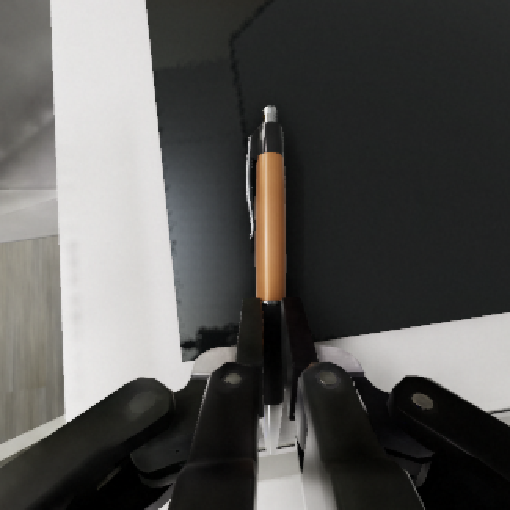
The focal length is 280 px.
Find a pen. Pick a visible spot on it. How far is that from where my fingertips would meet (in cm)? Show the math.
Where the fingertips would meet: at (271, 319), depth ≈ 10.9 cm
Pen: at (264, 159), depth ≈ 11.3 cm
Forward = object depth − fingertip depth = 11.3 − 10.9 = 0.4 cm
Right of the fingertips ≈ -0.2 cm
Down from the fingertips ≈ -6.5 cm
Distance = √(forward² + right² + down²) = √(0.4² + (-0.2)² + (-6.5)²) = 6.5 cm
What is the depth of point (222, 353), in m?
0.079
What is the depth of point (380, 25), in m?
0.145
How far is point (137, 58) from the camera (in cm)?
14.4
